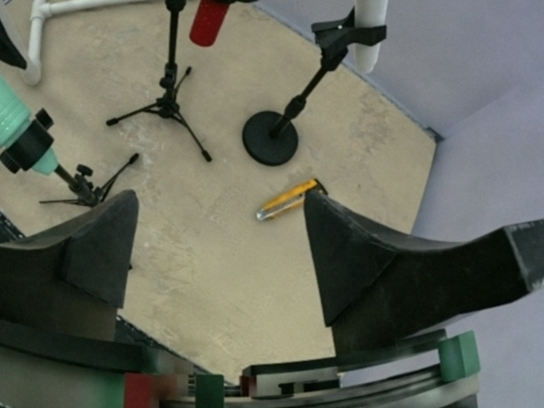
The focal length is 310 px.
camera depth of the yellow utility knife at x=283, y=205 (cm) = 55.8
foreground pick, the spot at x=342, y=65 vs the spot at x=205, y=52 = spot at x=205, y=52
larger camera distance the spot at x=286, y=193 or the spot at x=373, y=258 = spot at x=286, y=193
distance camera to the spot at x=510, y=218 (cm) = 42.7
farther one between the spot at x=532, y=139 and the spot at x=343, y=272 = spot at x=532, y=139
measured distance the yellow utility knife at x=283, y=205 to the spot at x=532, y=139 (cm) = 49.5
